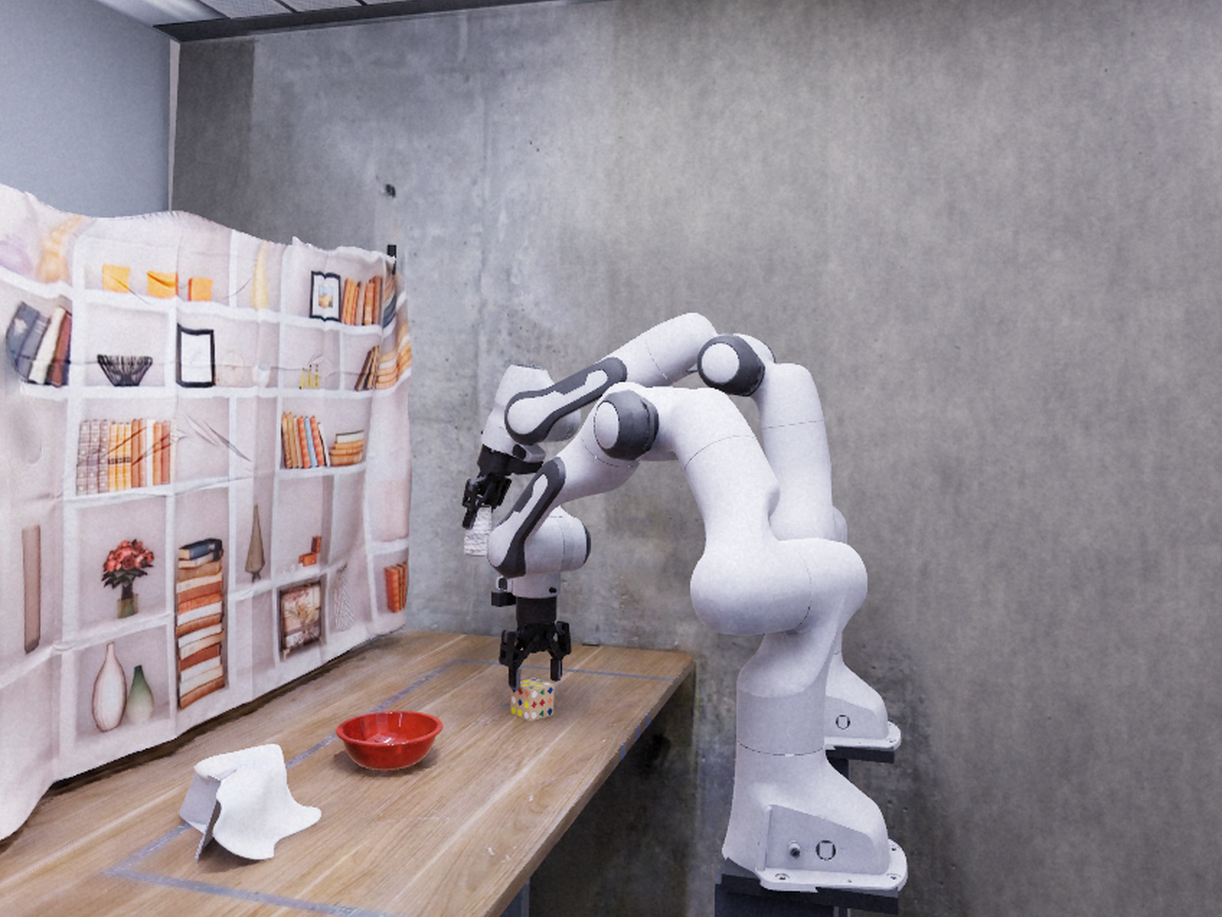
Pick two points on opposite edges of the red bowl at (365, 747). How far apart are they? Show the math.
Real size ≈ 13.9 cm
Edge pixels: (342, 740), (434, 740)
Apparent size = 434 - 342 = 92 px
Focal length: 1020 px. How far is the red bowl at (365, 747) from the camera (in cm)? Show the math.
Depth = focal length · real size / apparent size = 1020 · 13.9 / 92 = 154.1 cm
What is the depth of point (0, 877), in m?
1.202
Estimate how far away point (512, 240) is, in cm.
251.6
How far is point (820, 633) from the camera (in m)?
1.263
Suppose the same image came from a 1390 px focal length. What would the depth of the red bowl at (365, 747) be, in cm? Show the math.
Depth = focal length · real size / apparent size = 1390 · 13.9 / 92 = 210.0 cm
